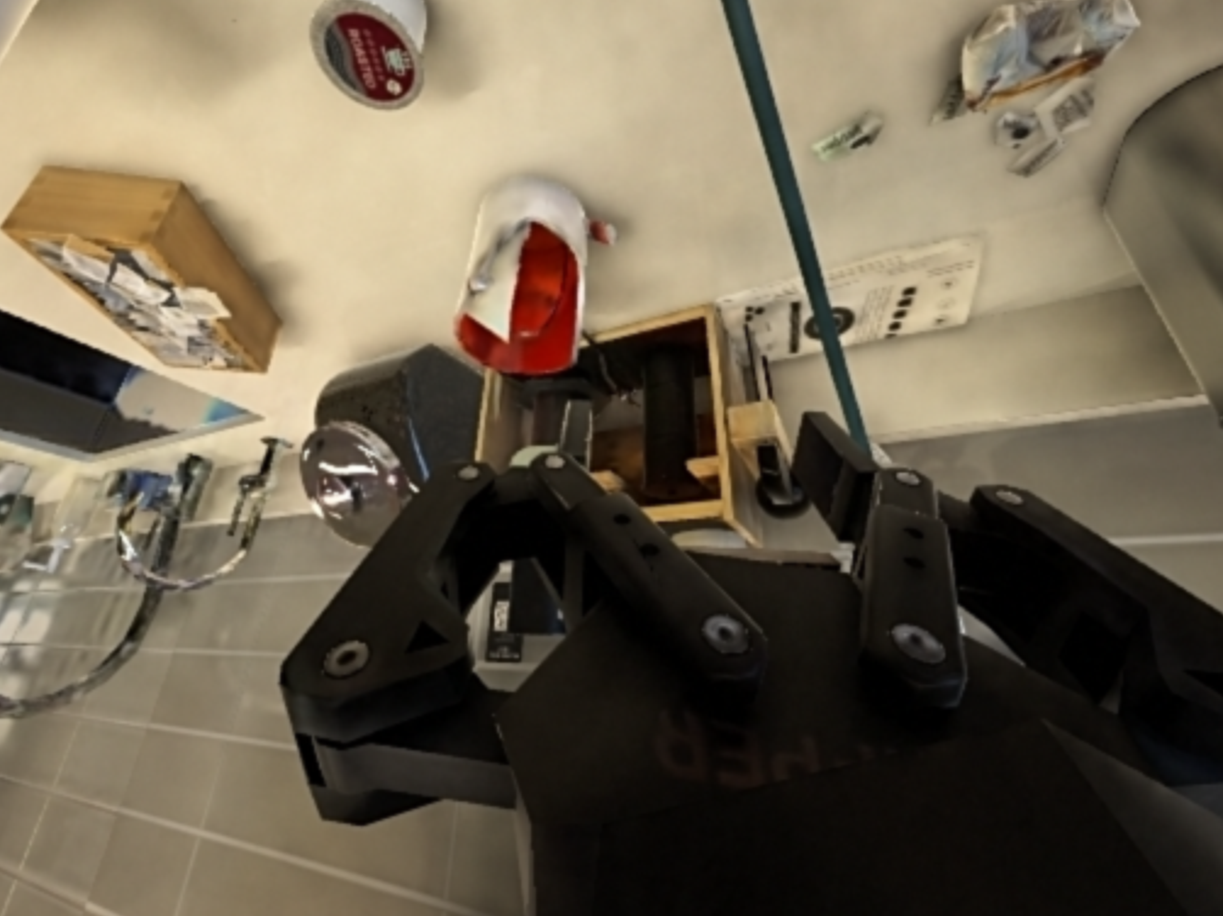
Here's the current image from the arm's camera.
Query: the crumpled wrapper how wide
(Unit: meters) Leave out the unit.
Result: 0.041
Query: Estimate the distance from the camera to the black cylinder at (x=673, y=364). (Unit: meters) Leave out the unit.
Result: 0.506
